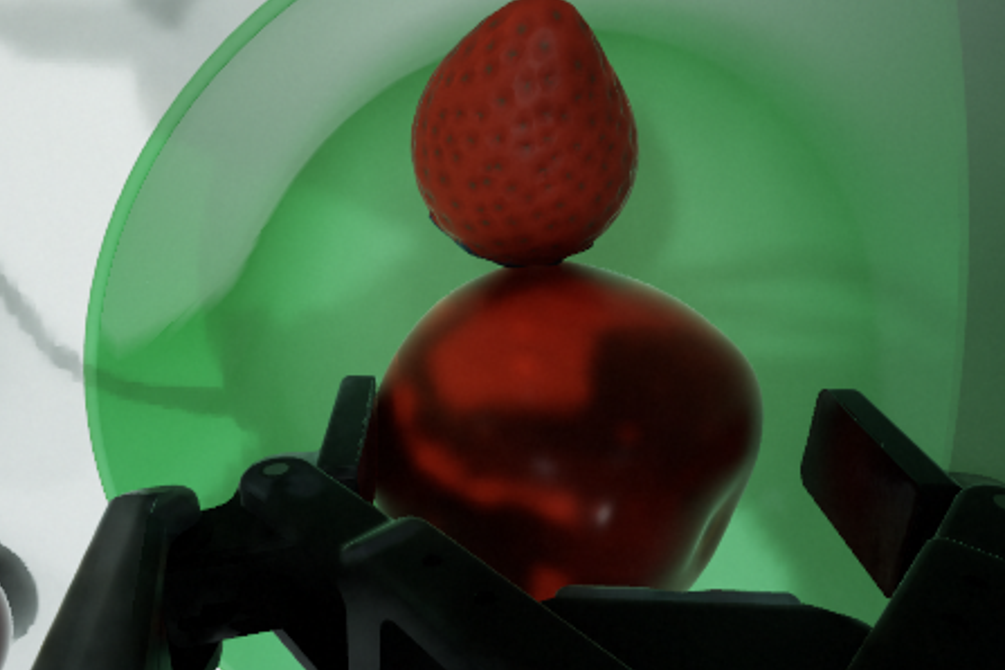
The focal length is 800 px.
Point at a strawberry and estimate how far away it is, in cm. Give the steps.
Location: (520, 185)
Edge pixels: (463, 37), (581, 251)
Size in pixels = sqrt((581 - 463)^2 + (251 - 37)^2) = 244 px
Physical size ≈ 4.3 cm
Distance from the camera = focal length * physical size / size in pixels = 800 * 4.3 / 244 = 14.1 cm
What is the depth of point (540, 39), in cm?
12.7
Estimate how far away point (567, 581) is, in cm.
13.1
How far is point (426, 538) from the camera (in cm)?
9.6
